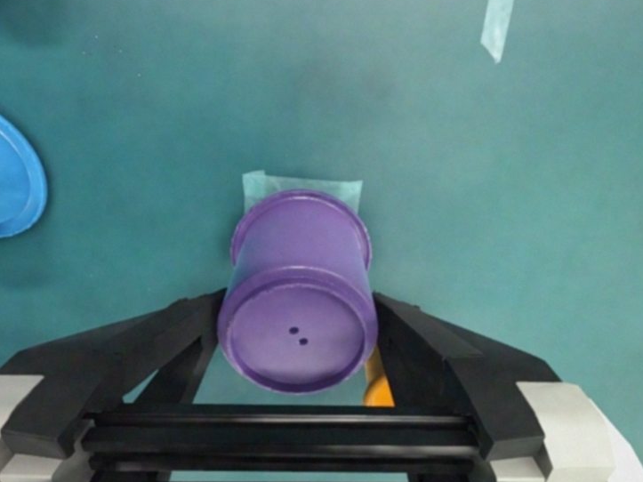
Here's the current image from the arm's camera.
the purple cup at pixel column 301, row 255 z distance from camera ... 12.5 centimeters
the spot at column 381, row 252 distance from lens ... 21.5 centimeters
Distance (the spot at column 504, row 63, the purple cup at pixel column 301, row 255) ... 14.4 centimeters
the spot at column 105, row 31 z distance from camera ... 16.6 centimeters
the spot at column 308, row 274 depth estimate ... 12.0 centimeters
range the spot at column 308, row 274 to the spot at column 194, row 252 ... 11.8 centimeters
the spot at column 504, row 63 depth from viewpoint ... 17.3 centimeters
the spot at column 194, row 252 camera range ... 21.3 centimeters
